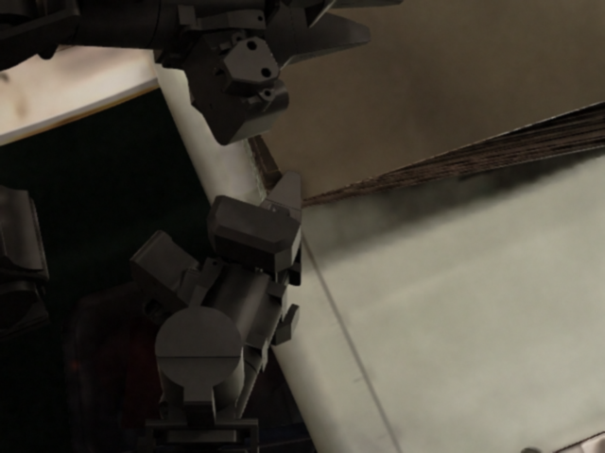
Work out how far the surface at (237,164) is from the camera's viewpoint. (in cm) That's 159 cm.
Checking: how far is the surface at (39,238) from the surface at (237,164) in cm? It's about 22 cm.
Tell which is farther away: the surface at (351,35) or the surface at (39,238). I think the surface at (39,238).
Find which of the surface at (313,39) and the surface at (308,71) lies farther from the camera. I'd go with the surface at (308,71).
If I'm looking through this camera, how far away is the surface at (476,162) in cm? It's about 157 cm away.
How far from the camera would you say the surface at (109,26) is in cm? About 109 cm from the camera.
